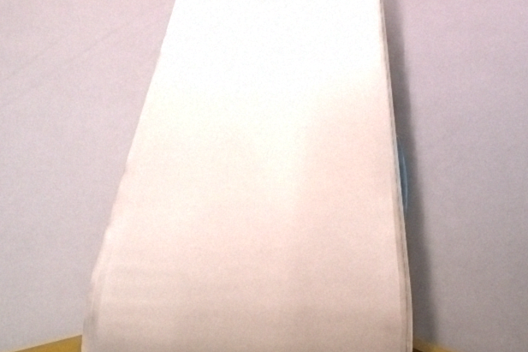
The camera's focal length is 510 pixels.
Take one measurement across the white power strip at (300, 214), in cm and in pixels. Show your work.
True size ~ 2.7 cm
Edges: (110, 214), (406, 214)
Size in pixels = 406 - 110 = 296 px
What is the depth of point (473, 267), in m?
0.130
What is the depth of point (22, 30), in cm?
18.0
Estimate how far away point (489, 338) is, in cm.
12.0
